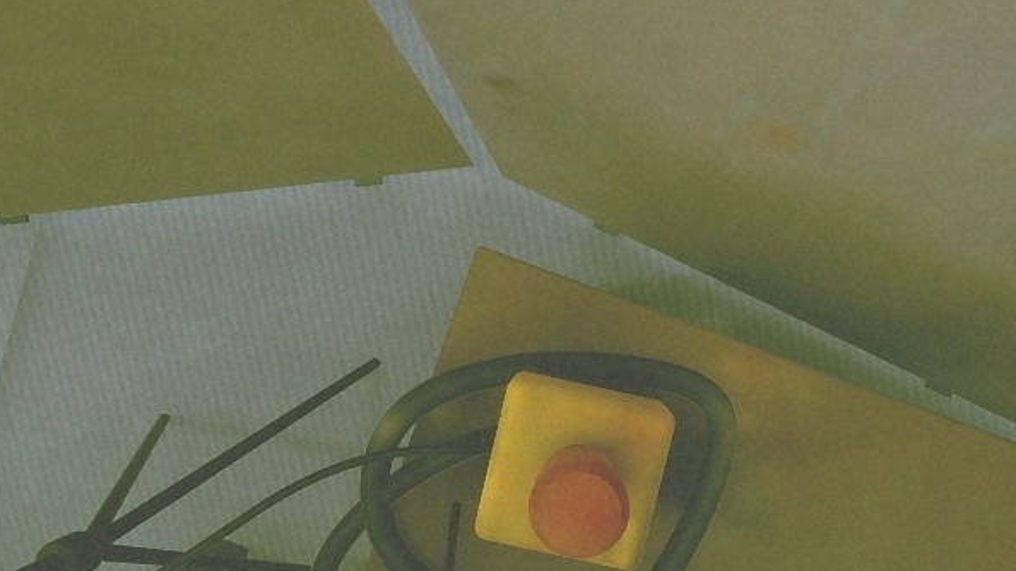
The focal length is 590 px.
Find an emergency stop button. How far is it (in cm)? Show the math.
Location: (546, 453)
Edge pixels: (492, 449), (658, 487)
Apparent span = √((658 - 492)² + (487 - 449)²) = 170 px
True span ≈ 7.2 cm
Distance from the camera = focal length · true span / apparent span = 590 · 7.2 / 170 = 25.0 cm
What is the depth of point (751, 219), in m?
0.486
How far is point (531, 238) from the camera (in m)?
0.877
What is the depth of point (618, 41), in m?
0.292
